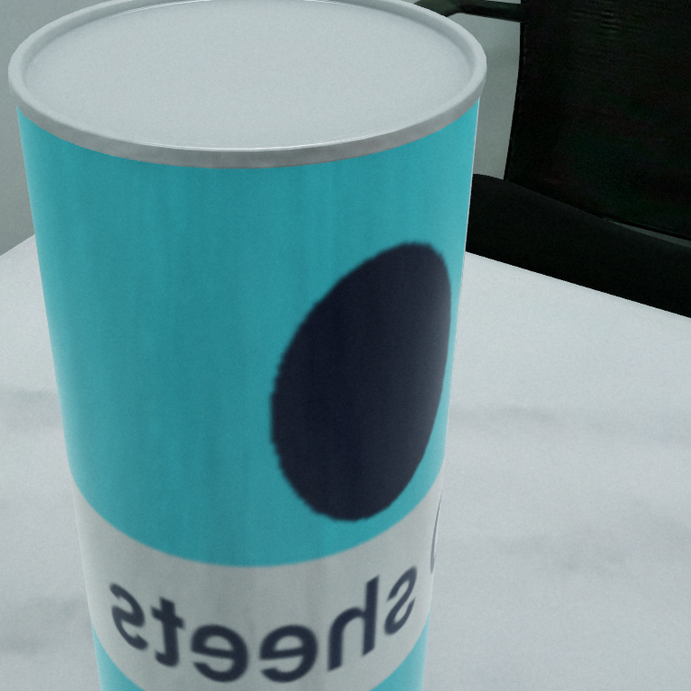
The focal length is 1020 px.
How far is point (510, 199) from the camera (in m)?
1.051
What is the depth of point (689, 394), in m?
0.331
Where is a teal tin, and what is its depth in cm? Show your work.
Pixel: (244, 449)
Edges: (49, 338), (456, 338)
Span in the image = 456 - 49 = 407 px
Actual span: about 5.6 cm
Depth = focal length * actual span / span in the image = 1020 * 5.6 / 407 = 14.0 cm
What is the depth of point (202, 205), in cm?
11.4
